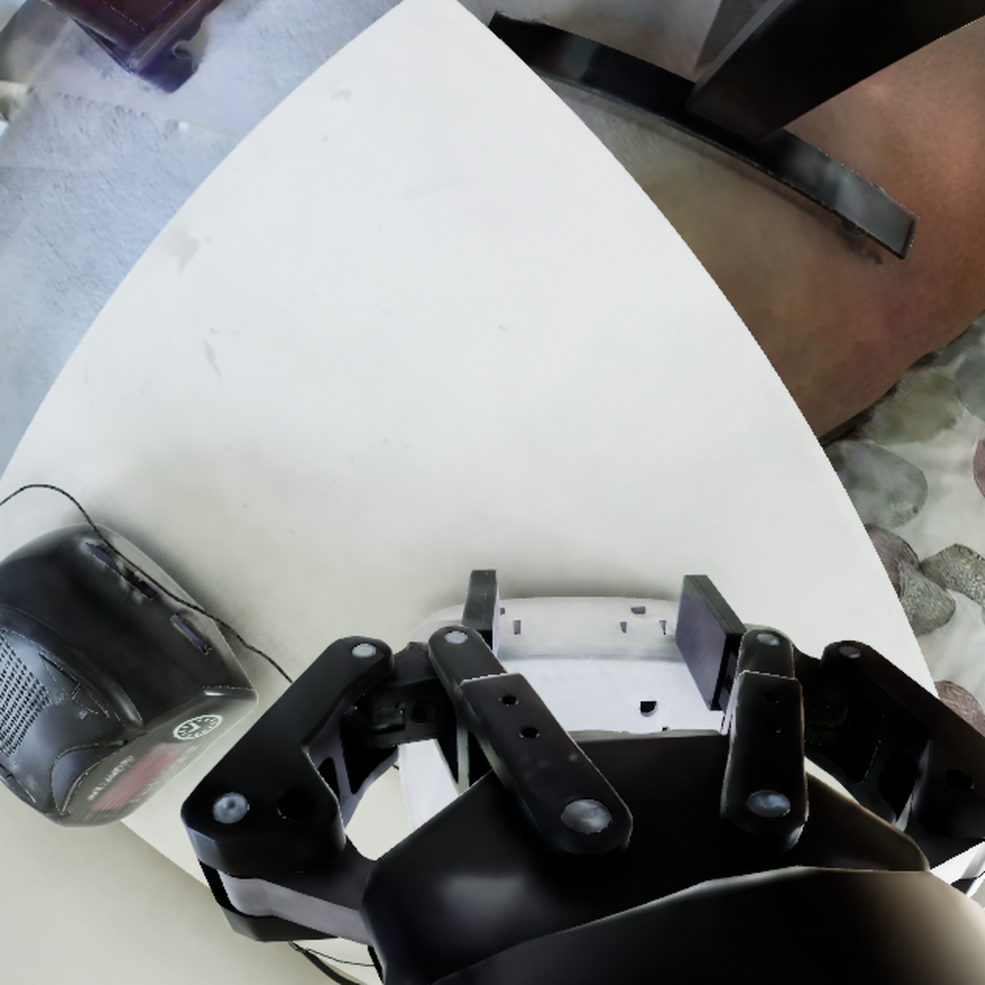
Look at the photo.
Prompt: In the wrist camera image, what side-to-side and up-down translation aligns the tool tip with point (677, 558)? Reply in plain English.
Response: The in-plane displacement between the gripper axis and point (677, 558) amounts to 3.3 centimetres to the right and 0.2 centimetres up.

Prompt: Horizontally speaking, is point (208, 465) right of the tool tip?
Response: no

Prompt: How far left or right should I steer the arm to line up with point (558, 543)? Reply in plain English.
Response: The left/right gap between the gripper fingers and point (558, 543) measures 0.7 centimetres to the left.

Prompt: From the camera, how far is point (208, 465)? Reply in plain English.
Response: The depth at point (208, 465) is 18.7 centimetres.

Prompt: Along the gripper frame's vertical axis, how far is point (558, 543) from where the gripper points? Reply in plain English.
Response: In the wrist camera image, the vertical offset of point (558, 543) from the gripper's pointing line is 0.7 centimetres up.

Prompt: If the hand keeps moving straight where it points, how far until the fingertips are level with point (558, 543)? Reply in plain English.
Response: In the gripper's forward direction, the gap from the tips to point (558, 543) measures 2.9 centimetres.

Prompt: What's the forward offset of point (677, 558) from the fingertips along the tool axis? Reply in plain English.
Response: The forward distance from the fingertips along the gripper's axis to point (677, 558) is 2.9 centimetres.

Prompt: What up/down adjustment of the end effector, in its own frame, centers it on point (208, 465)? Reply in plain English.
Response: The gripper's vertical error to point (208, 465), expressed in its own frame, is 3.5 centimetres up.

